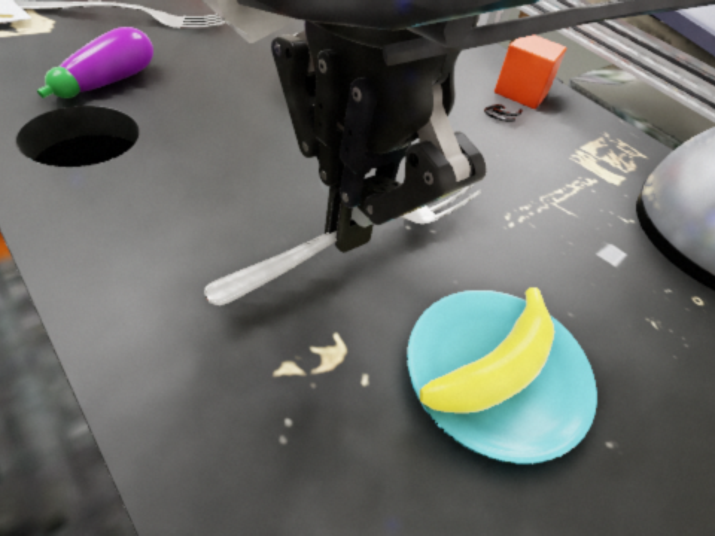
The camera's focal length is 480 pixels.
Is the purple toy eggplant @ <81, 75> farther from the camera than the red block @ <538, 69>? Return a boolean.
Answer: false
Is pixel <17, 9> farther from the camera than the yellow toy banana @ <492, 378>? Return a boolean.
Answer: true
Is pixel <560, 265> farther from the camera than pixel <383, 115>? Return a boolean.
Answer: true
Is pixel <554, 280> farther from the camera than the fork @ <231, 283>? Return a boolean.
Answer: true
